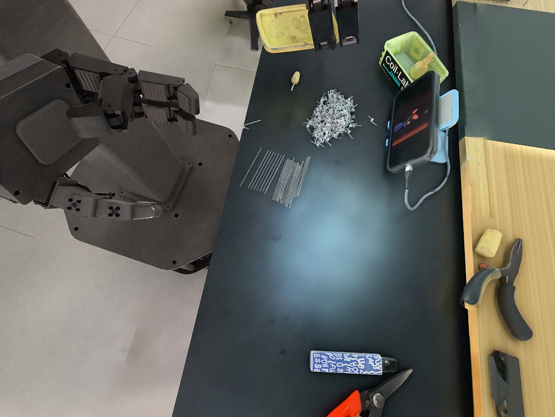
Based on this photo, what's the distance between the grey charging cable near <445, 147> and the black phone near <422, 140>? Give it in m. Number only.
0.098
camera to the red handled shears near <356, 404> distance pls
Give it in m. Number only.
0.311
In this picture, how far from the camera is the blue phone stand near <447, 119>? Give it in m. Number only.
0.349
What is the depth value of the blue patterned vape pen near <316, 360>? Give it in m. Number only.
0.325
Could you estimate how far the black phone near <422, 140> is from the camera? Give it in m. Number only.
0.362
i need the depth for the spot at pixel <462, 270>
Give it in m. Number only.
0.375
